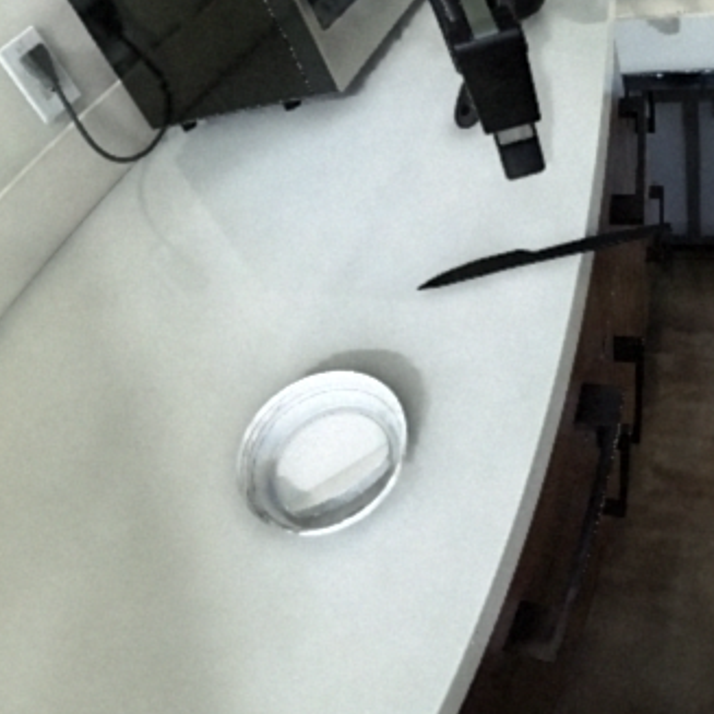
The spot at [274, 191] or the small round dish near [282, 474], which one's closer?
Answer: small round dish near [282, 474]
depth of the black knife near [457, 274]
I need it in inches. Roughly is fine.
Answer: 14
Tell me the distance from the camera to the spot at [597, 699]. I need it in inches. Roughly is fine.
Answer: 33
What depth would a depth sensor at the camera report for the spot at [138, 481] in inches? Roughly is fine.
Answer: 14
